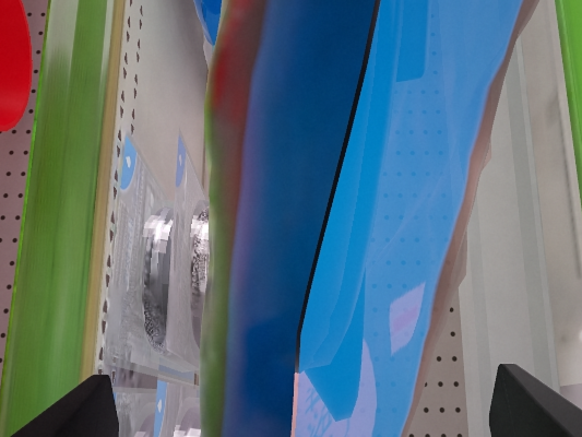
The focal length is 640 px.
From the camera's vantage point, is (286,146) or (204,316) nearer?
(286,146)

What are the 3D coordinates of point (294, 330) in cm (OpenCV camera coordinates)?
(0.0, 1.3, 7.5)

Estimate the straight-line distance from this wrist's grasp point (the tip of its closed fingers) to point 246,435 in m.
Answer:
0.022

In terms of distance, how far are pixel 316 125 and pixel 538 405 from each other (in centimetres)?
5.6

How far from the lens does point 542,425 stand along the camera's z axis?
0.090 metres

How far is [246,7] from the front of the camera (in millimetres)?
78

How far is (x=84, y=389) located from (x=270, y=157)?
57mm

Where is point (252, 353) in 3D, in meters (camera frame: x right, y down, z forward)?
(-0.005, 0.018, 0.085)

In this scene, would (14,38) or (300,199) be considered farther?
(14,38)

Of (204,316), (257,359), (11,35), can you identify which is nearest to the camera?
(257,359)

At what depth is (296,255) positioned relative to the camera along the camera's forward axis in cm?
7.1

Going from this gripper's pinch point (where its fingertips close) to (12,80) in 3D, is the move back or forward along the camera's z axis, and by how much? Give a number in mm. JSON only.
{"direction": "forward", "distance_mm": 597}

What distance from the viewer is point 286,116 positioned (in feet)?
0.221

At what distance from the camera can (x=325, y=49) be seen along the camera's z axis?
0.062 meters

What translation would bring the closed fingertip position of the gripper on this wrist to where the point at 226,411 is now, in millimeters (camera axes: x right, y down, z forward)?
(-12, -2, -14)

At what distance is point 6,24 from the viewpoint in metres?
0.703

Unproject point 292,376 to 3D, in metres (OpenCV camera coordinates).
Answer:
(0.000, 0.020, 0.079)

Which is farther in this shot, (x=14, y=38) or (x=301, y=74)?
(x=14, y=38)

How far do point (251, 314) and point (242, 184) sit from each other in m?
0.017

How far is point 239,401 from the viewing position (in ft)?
0.309

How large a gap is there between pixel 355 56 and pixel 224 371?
0.191 ft

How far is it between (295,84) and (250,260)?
0.080 ft

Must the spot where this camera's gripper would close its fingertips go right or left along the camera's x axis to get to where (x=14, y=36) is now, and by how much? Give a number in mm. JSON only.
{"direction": "left", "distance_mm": 306}

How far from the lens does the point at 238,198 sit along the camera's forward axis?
0.273 ft

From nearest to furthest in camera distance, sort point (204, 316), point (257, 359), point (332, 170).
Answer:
point (332, 170)
point (257, 359)
point (204, 316)

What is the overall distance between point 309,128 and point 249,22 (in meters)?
0.019

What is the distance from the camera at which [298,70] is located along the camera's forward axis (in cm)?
6.5
